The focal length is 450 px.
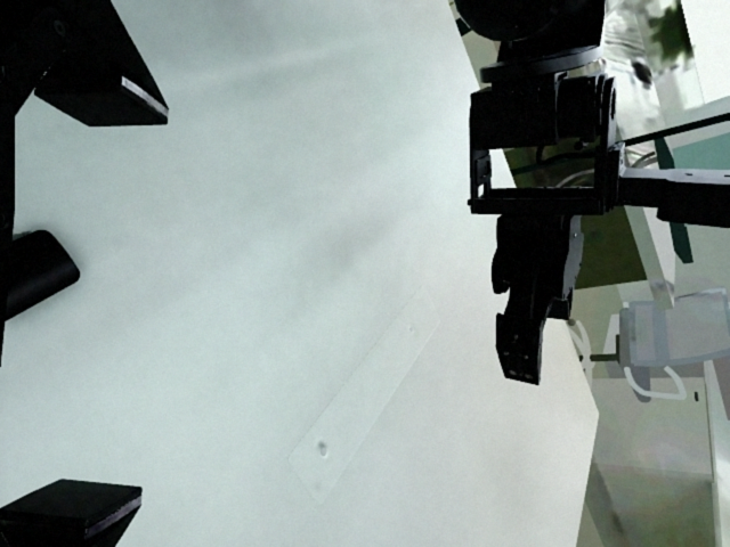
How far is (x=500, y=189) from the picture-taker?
1.269ft

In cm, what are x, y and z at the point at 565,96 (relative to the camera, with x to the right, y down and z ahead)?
(13.5, -12.0, 30.5)

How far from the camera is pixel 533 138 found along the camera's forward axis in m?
0.324

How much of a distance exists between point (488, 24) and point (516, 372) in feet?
0.811

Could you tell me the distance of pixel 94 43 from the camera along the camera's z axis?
0.107 meters

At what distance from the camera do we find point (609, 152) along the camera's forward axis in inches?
11.92

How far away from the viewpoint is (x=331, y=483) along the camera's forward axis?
0.419m

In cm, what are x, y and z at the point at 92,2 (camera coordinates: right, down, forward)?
(-6.3, -6.3, 10.4)

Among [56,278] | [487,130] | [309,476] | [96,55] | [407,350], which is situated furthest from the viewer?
[407,350]

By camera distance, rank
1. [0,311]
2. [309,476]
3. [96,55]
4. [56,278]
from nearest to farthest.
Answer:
[0,311] → [96,55] → [56,278] → [309,476]

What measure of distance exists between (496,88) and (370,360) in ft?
0.970

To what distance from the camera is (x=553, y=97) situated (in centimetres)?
30.6

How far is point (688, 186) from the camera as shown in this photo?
0.922 ft

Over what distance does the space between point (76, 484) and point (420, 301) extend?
477 mm

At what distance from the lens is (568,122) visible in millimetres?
309

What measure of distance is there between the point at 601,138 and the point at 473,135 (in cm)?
8.8

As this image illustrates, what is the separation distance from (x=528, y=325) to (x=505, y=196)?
119 mm

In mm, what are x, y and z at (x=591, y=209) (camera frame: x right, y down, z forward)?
(160, -46, 319)

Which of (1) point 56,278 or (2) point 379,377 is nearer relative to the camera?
(1) point 56,278

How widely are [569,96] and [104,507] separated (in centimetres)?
33.1

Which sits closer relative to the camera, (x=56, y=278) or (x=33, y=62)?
(x=33, y=62)

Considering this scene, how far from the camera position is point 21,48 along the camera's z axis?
8.6 cm

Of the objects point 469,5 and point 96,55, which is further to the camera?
point 469,5
